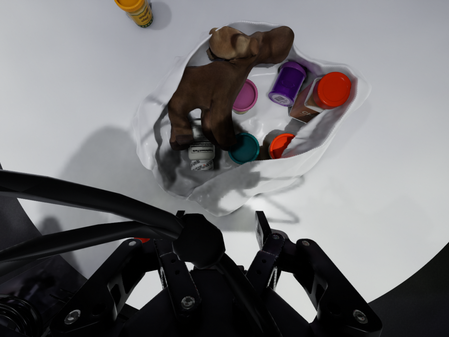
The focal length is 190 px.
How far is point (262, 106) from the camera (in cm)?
34.7
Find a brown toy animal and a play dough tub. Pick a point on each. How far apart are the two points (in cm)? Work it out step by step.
Brown toy animal: at (210, 90), depth ≈ 25.7 cm
Play dough tub: at (145, 19), depth ≈ 34.0 cm
Difference across the image ≈ 20.0 cm
Depth difference = 34.0 - 25.7 = 8.3 cm
Total distance = √(difference across the image² + depth difference²) = √(20.0² + 8.3²) = 21.7 cm
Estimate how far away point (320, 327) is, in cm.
8.7
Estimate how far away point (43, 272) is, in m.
0.826
